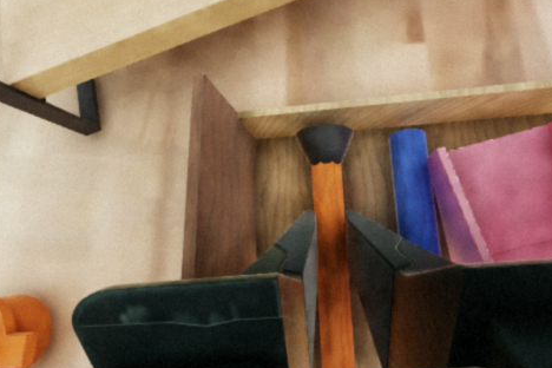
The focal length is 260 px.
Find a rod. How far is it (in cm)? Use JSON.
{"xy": [421, 203], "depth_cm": 9.9}
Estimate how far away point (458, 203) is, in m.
0.086
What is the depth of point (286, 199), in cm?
12.1
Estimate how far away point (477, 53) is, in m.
0.131
